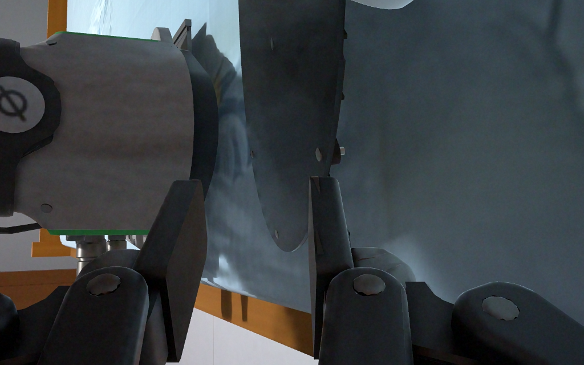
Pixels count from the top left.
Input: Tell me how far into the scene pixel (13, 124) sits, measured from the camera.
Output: 295 mm.
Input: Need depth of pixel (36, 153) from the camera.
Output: 307 mm.
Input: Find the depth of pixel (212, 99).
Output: 353 mm.
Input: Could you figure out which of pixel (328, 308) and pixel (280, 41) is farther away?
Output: Pixel (280, 41).
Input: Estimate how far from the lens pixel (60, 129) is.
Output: 310 mm.
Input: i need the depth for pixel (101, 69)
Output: 334 mm.
